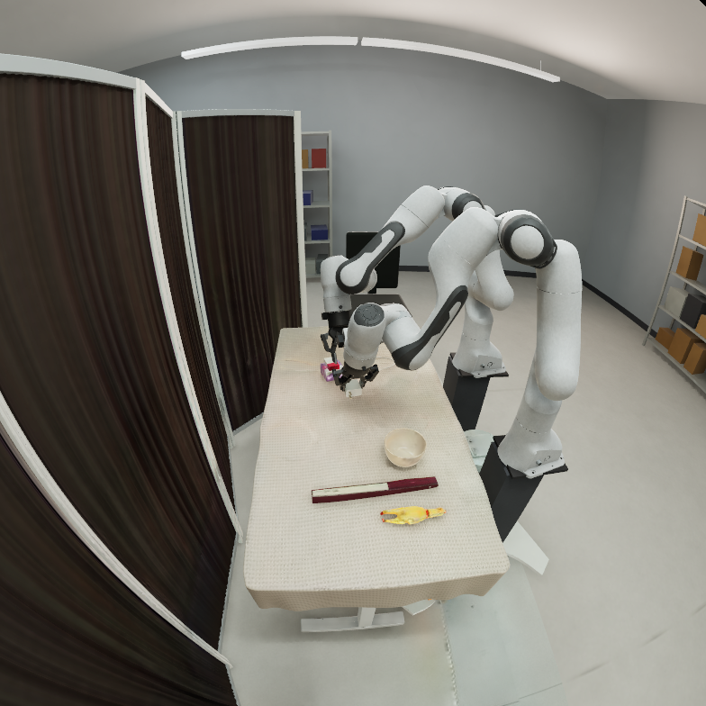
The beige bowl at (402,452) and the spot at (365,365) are 27.9 centimetres apart.
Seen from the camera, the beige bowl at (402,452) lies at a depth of 99.7 centimetres.
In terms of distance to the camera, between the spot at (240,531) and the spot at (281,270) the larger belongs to the spot at (281,270).
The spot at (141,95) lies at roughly 59.9 centimetres from the camera.
